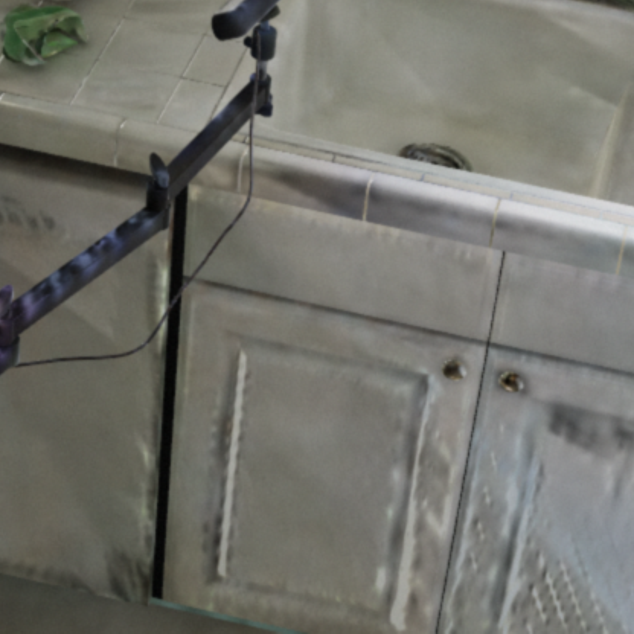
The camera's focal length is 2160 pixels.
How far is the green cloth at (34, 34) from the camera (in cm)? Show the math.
True size ≈ 10.9 cm
Opposite edges: (0, 34), (86, 34)
Size in the image = 86 - 0 = 86 px
Depth = focal length × true size / size in the image = 2160 × 10.9 / 86 = 273.8 cm
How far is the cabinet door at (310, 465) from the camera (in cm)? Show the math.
True size ≈ 39.7 cm
Opposite edges: (172, 441), (459, 492)
Size in the image = √((459 - 172)² + (492 - 441)²) = 291 px
Depth = focal length × true size / size in the image = 2160 × 39.7 / 291 = 294.7 cm
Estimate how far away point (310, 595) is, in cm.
306.4
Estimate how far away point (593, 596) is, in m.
2.963
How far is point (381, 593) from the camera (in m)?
3.037
